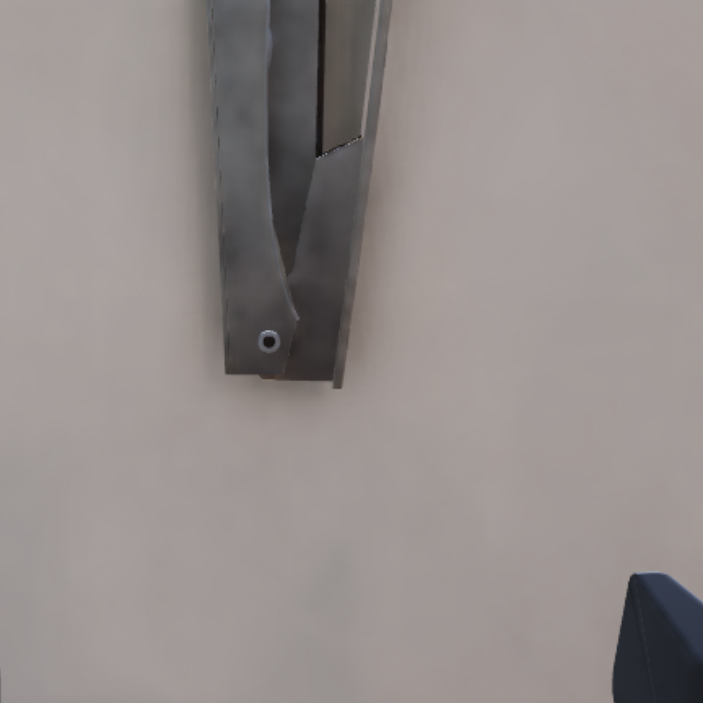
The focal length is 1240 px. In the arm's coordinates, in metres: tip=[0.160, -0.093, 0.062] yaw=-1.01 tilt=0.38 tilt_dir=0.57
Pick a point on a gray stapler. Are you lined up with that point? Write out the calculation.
Gray stapler: pixel (264, 75)
Spot straight below the gripper: (301, 389)
Error right in the picture ≈ -0.005 m
Error up in the picture ≈ 0.050 m
Picture right, in the arm's axes = (cos(yaw), sin(yaw)) = (cos(-1.01), sin(-1.01)) = (0.532, -0.847)
Picture up, in the arm's axes = (-sin(yaw), cos(yaw)) = (0.847, 0.532)
Move = error right × picture right + error up × picture up = -0.005 × (0.532, -0.847) + 0.050 × (0.847, 0.532) = (0.040, 0.031) m
New position = tip + move = (0.160, -0.093) + (0.040, 0.031) = (0.200, -0.062) m
Length of the move = √(0.040² + 0.031²) = 0.051 m
Lined up (within 0.02 m)? 0.051 ≥ 0.02, so no
